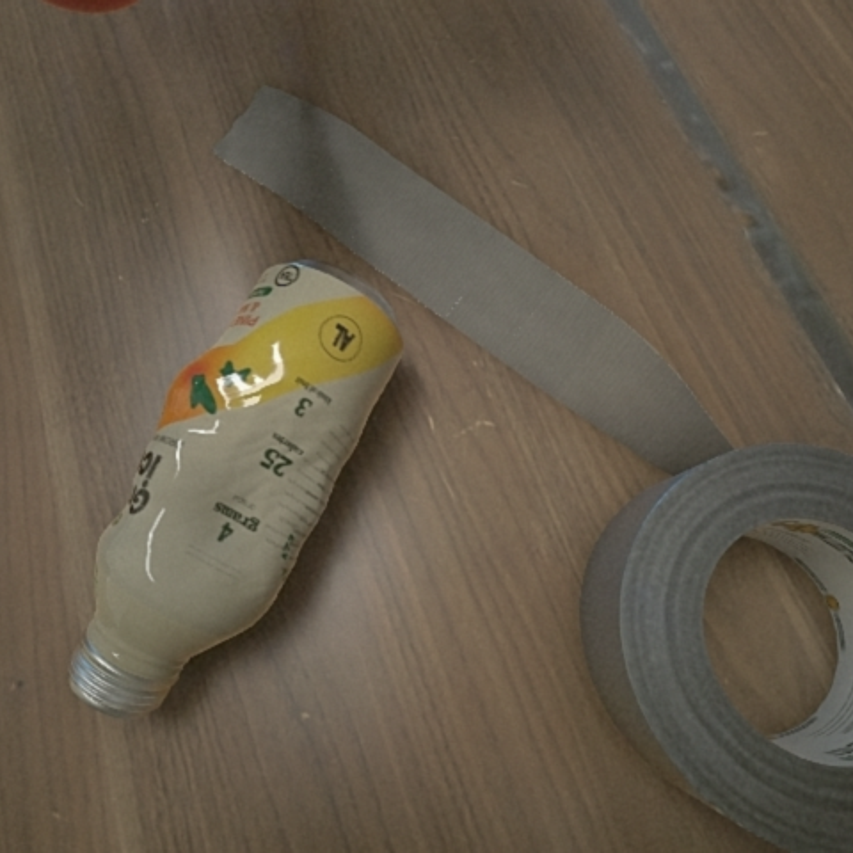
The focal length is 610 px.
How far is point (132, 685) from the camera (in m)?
0.209
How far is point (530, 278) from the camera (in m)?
0.278
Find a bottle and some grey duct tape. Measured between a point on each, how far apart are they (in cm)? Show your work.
Bottle: at (244, 526), depth ≈ 21.2 cm
Grey duct tape: at (669, 541), depth ≈ 21.2 cm
Gap across the image ≈ 14.9 cm
Depth gap = 21.2 - 21.2 = 0.0 cm
Straight-line distance = sqrt(gap across the image^2 + depth gap^2) = sqrt(14.9^2 + 0.0^2) = 14.9 cm
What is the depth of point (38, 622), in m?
0.253
